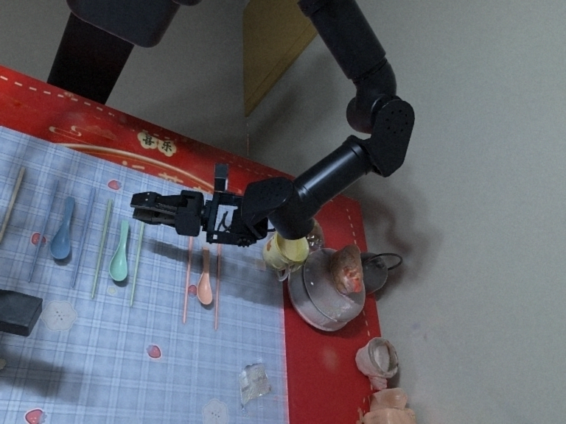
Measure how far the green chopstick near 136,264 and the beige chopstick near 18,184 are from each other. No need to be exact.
28 cm
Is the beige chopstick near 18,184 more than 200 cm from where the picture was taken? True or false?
false
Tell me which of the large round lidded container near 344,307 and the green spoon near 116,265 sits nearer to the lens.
the green spoon
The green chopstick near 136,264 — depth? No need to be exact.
99 cm
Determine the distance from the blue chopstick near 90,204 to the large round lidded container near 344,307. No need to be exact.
63 cm
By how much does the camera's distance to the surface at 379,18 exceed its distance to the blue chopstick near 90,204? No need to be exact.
79 cm
